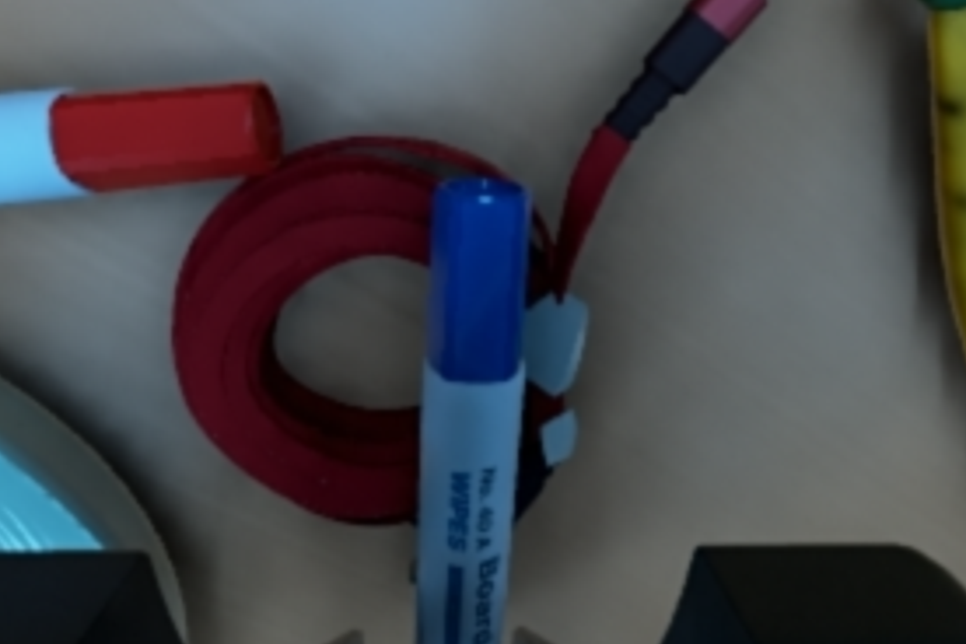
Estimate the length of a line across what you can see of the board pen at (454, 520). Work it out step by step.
True size ≈ 1.7 cm
Edges: (420, 519), (510, 522)
Size in the image = sqrt((510 - 420)^2 + (522 - 519)^2) = 90 px
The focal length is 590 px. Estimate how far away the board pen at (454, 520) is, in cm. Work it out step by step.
Depth = focal length * true size / size in the image = 590 * 1.7 / 90 = 11.1 cm
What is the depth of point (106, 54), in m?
0.105
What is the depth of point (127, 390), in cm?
13.2
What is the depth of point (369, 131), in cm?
11.1
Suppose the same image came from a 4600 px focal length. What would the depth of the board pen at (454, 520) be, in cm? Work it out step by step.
Depth = focal length * true size / size in the image = 4600 * 1.7 / 90 = 86.9 cm
